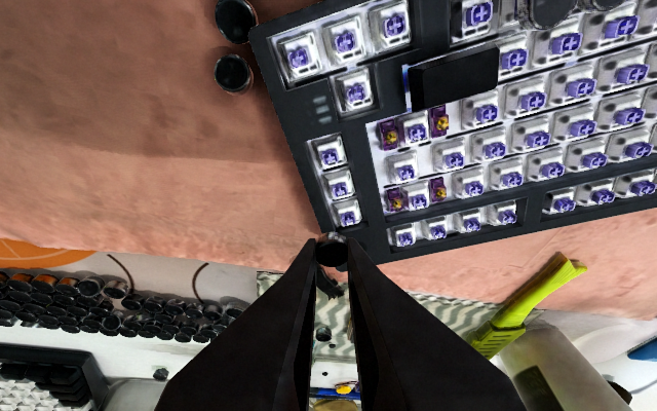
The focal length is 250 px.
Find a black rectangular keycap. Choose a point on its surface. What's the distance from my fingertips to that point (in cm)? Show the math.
Where the fingertips would meet: at (331, 248), depth: about 11.6 cm
Black rectangular keycap: at (446, 82), depth: about 9.4 cm
Ahead = object depth - fingertip depth = 9.4 - 11.6 = -2.2 cm
Right of the fingertips: about 4.3 cm
Down from the fingertips: about -6.6 cm
Total distance = sqrt(ahead^2 + right^2 + down^2) = sqrt((-2.2)^2 + 4.3^2 + (-6.6)^2) = 8.2 cm
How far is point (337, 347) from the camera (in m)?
0.28
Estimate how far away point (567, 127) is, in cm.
11.7
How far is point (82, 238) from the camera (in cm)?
18.3
